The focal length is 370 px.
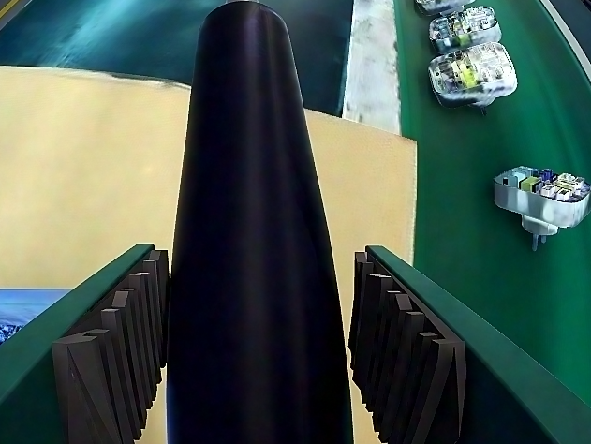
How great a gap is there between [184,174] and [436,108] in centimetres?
30.7

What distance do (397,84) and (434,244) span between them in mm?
157

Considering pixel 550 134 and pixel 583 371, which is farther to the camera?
pixel 550 134

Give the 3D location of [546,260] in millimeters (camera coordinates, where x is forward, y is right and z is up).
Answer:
(277, 225, -27)

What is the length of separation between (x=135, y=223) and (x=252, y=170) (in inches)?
6.20

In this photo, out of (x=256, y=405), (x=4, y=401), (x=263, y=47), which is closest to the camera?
(x=4, y=401)

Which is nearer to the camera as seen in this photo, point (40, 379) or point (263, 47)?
point (40, 379)

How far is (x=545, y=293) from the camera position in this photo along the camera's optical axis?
0.261 metres

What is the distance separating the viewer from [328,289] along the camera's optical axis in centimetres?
7.1

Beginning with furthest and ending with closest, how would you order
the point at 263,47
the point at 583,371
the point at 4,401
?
the point at 583,371, the point at 263,47, the point at 4,401

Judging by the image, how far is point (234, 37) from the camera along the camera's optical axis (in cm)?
10.2

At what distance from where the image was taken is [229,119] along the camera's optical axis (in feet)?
0.276

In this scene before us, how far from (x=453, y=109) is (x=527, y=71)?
0.745ft

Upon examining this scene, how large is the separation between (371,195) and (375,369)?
0.203 m

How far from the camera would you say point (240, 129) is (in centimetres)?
8.2

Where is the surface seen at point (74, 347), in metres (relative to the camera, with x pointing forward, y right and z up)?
(0.033, -0.023, -0.013)

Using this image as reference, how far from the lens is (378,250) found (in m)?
0.076

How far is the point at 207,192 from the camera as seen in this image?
0.075 m

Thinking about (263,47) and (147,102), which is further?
(147,102)

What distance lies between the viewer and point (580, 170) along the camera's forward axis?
1.174 ft

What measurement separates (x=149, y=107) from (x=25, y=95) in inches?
4.56

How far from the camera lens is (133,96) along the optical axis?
25.1 centimetres

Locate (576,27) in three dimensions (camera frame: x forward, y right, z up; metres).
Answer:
(0.662, 0.716, 0.508)
